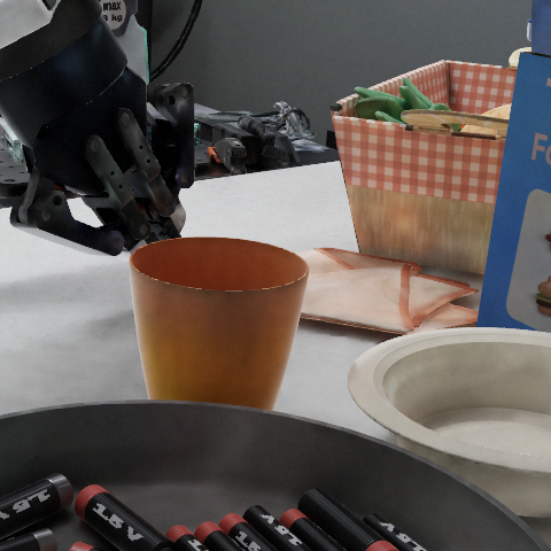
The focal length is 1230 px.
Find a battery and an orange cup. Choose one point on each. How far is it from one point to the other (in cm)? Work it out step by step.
Battery: pixel (8, 517), depth ≈ 44.9 cm
Orange cup: pixel (186, 300), depth ≈ 50.4 cm
Difference across the image ≈ 10.1 cm
Depth difference = 50.4 − 44.9 = 5.5 cm
Total distance = √(difference across the image² + depth difference²) = √(10.1² + 5.5²) = 11.5 cm
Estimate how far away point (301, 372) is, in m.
0.63
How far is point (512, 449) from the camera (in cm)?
54.9
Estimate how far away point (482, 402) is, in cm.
58.2
